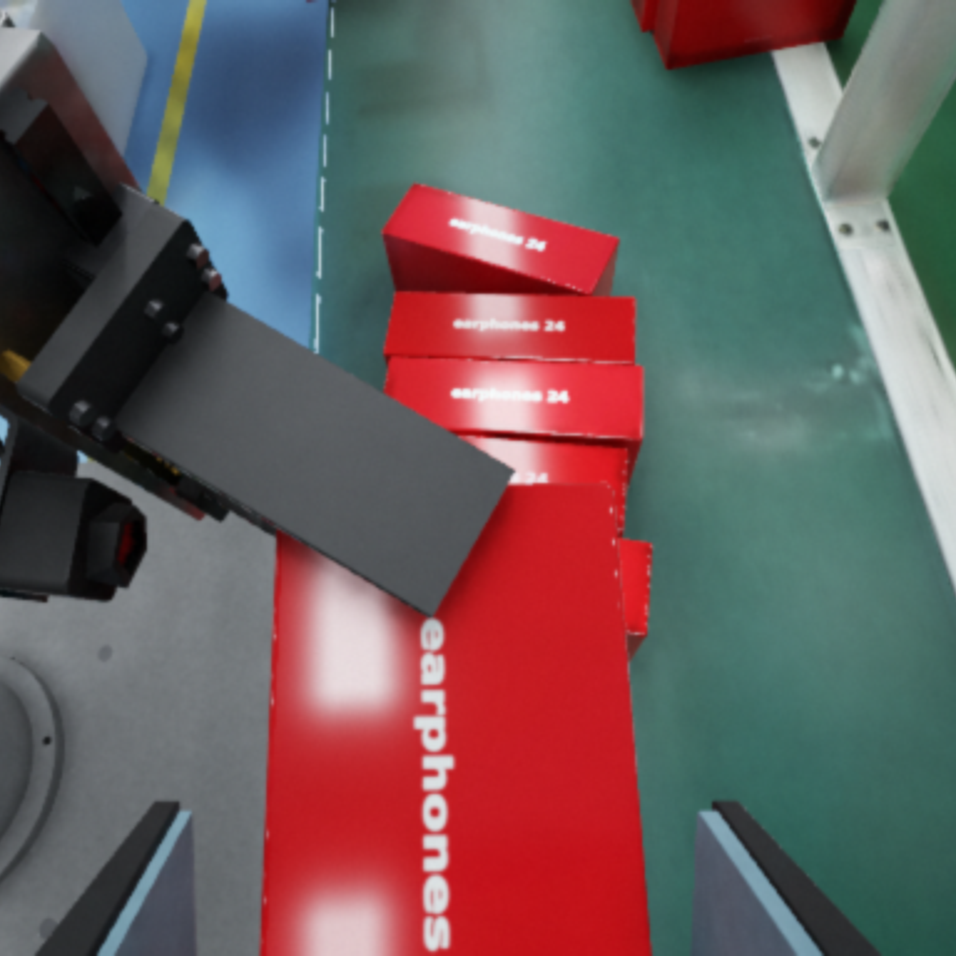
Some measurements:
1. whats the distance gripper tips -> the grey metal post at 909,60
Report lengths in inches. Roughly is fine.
The grey metal post at 909,60 is located 17 in from the end effector's fingertips.
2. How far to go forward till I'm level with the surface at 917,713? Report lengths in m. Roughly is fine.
The approach depth from the fingertips to the surface at 917,713 is about 0.19 m.
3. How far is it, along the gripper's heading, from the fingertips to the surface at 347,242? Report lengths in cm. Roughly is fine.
The forward distance from the fingertips along the approach axis to the surface at 347,242 is 39 cm.
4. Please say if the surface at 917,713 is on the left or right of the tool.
For alignment with the surface at 917,713, the direction of travel is right.
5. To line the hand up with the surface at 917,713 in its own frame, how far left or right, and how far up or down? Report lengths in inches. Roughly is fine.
To center the surface at 917,713 on the tool axis, the gripper moves 8 in to the right and 2 in down.
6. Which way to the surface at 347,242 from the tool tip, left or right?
To grasp the surface at 347,242, the jaws have to slide left.
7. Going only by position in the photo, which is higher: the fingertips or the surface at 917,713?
In the photo, the surface at 917,713 appears higher than the fingertips.
